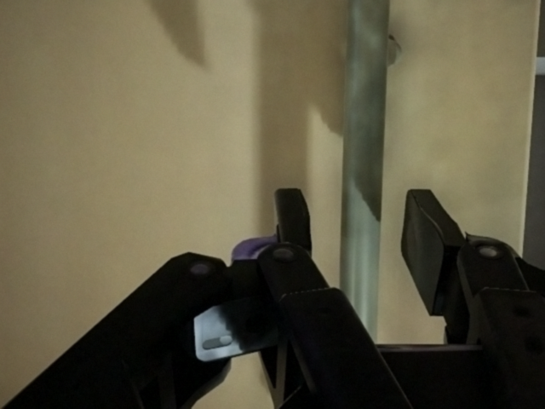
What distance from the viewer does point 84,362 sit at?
0.092 metres

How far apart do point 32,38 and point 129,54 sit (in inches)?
2.09

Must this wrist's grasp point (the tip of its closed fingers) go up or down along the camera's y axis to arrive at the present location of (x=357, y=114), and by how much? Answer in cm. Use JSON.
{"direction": "up", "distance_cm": 3.0}

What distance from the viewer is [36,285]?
276 millimetres

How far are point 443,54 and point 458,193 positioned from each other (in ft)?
0.147

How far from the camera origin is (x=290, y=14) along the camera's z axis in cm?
20.1

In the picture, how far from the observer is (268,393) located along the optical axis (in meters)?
0.230

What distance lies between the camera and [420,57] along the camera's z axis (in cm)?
18.5

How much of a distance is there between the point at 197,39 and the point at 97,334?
0.146 meters

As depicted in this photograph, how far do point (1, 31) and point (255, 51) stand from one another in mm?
129

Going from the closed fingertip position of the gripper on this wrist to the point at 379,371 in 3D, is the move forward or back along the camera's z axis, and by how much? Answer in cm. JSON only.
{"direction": "back", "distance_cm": 8.9}

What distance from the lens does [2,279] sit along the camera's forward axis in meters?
0.285

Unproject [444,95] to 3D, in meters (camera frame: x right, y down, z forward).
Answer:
(0.055, -0.035, 0.184)

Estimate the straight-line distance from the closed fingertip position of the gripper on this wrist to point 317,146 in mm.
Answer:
41

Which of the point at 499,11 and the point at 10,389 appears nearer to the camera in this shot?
the point at 499,11

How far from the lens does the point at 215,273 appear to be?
0.388 feet

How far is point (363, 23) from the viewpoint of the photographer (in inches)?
6.25

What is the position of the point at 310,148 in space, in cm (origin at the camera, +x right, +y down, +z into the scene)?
(1.4, -2.0, 20.6)

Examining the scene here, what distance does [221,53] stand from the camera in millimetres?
214

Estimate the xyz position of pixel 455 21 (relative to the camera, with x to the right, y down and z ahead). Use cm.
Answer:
(5.7, -5.7, 17.9)

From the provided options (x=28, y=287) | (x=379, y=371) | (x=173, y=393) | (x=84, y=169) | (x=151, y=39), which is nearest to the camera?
(x=379, y=371)

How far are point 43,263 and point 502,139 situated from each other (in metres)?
0.209

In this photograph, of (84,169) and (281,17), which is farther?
(84,169)

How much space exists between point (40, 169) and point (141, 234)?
0.200 ft

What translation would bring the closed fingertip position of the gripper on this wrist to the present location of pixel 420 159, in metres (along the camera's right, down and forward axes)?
(0.025, -0.019, 0.017)

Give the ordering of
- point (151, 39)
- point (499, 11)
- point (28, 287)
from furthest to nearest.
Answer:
point (28, 287) → point (151, 39) → point (499, 11)

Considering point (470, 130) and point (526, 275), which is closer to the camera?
point (526, 275)
